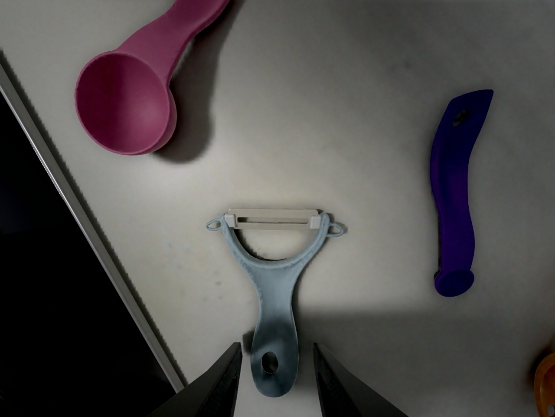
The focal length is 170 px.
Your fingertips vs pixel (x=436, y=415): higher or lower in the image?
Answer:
The fingertips are higher in the image.
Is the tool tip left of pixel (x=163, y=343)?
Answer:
no
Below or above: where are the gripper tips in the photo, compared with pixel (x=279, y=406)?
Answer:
The gripper tips appear above pixel (x=279, y=406) in the photo.
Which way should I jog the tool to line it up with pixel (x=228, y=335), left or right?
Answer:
Left, that's it.
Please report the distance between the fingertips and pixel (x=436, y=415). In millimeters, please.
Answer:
About 128 millimeters from pixel (x=436, y=415).
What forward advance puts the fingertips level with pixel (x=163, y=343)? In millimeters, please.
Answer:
Around 9 millimeters forward.
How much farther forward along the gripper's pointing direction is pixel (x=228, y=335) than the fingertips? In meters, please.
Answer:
Something like 0.006 meters.
